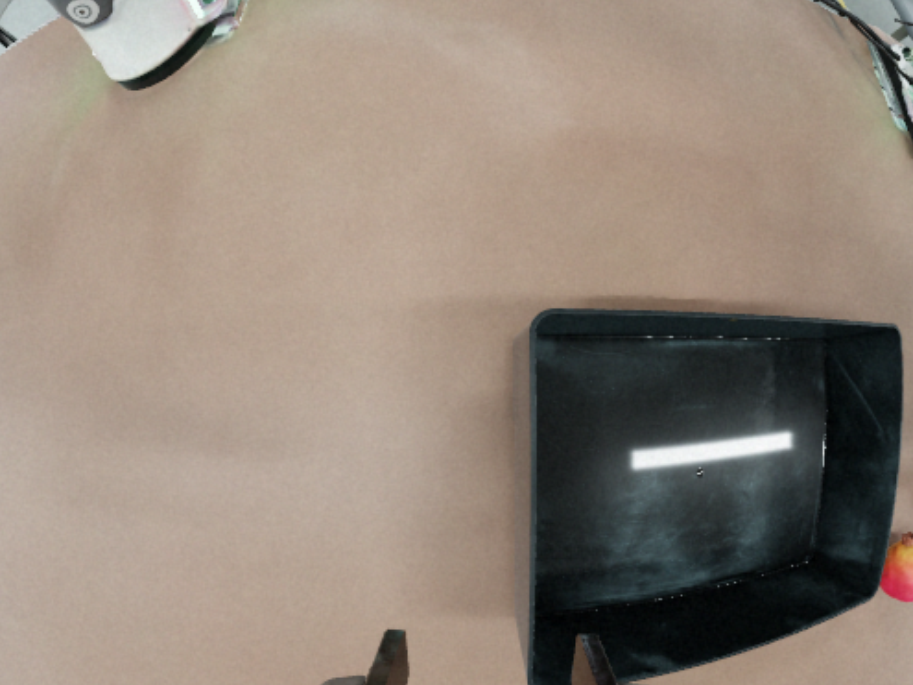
Question: For alignment with the black box near (694, 492), what lateral step should the arm take?
A: 0.171 m to the right B: 0.171 m to the left
Answer: A

Question: hey which is nearer the gripper tips, the point at (310, 624) or the point at (541, 200)?
A: the point at (541, 200) B: the point at (310, 624)
Answer: B

Question: Which way, and how far, should the hand shift sideways to be centered on the point at (438, 200)?
A: 0.039 m to the right B: 0.039 m to the left
Answer: B

